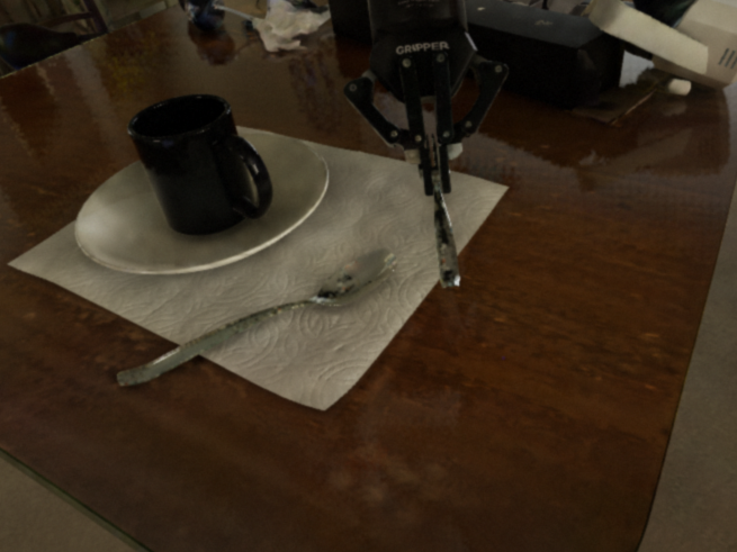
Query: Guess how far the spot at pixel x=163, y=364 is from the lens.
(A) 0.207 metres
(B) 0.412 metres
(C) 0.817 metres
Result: B
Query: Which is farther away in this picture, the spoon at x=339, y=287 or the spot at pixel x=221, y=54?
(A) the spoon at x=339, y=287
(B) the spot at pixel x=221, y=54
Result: B
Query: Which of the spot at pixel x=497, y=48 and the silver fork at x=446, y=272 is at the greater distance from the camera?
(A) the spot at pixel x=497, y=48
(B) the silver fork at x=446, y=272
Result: A
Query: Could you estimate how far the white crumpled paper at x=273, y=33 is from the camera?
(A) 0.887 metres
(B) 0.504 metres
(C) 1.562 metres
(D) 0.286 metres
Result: A
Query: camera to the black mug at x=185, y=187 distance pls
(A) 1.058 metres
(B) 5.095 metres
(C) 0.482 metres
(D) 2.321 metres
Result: C
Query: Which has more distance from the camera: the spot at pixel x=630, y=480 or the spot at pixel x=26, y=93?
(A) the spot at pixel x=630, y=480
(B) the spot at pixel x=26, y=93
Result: B
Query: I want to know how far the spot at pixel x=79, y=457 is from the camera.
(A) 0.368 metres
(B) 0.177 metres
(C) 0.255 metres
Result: A
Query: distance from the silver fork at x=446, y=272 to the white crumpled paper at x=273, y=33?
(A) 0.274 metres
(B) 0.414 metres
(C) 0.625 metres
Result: C
